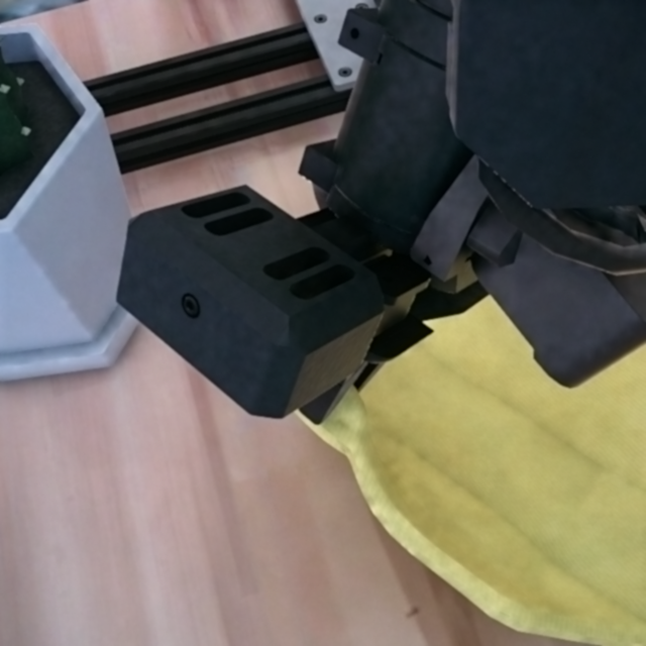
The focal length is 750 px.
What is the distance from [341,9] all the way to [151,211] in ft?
1.296

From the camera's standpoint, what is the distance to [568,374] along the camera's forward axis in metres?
0.199

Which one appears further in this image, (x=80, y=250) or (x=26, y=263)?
(x=80, y=250)

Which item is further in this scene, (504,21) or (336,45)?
(336,45)

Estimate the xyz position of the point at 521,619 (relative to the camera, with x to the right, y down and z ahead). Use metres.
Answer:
(0.069, 0.103, 0.260)

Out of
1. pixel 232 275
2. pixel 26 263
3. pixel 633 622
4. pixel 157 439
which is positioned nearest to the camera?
pixel 232 275

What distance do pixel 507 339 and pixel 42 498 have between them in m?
0.263

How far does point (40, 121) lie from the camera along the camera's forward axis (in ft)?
1.153

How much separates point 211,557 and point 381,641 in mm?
91

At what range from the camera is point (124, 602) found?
36.5cm

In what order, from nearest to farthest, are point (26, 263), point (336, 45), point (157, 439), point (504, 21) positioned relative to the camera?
point (504, 21) < point (26, 263) < point (157, 439) < point (336, 45)

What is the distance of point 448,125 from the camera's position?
19.4cm

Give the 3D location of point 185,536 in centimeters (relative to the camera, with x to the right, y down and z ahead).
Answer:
(-7.0, 10.8, 37.8)

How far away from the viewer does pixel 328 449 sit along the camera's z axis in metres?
0.395

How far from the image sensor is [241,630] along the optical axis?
355 millimetres

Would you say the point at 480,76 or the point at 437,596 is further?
the point at 437,596

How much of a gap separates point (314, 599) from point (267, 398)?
0.222 m

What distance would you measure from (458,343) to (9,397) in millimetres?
253

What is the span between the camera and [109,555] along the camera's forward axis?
14.80 inches

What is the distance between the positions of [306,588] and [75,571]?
116 millimetres

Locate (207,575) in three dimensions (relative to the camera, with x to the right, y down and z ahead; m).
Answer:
(-0.057, 0.124, 0.368)

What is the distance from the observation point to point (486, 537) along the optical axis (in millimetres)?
303

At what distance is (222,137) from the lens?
49.6cm
